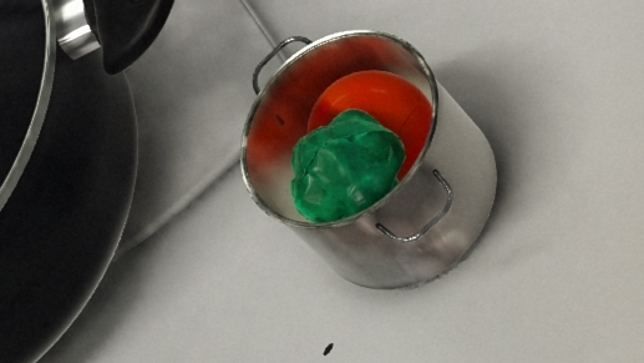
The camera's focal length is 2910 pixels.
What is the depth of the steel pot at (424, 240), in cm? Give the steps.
Actual size ≈ 8.7 cm
Opposite edges: (290, 229), (438, 81)
Size in pixels = √((438 - 290)² + (229 - 81)²) = 209 px
Distance = focal length · actual size / size in pixels = 2910 · 8.7 / 209 = 121.1 cm
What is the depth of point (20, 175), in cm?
125.0
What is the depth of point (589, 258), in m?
1.211
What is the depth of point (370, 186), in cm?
120.4
